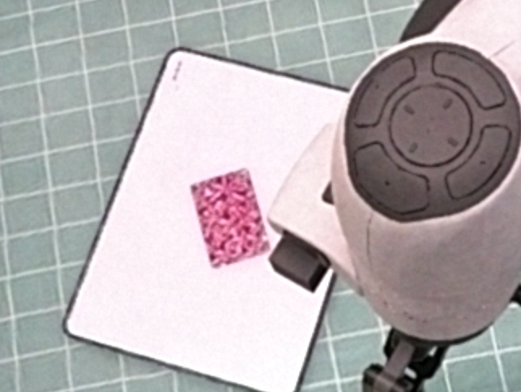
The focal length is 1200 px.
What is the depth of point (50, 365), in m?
1.09
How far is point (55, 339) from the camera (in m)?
1.10
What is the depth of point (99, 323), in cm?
109.3
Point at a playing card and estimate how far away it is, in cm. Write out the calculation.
Location: (227, 196)
Edge pixels: (200, 226), (260, 209)
Apparent size = sqrt((260 - 200)^2 + (226 - 209)^2) = 62 px
Physical size: about 5.7 cm
Distance = focal length * physical size / apparent size = 1200 * 5.7 / 62 = 110.3 cm
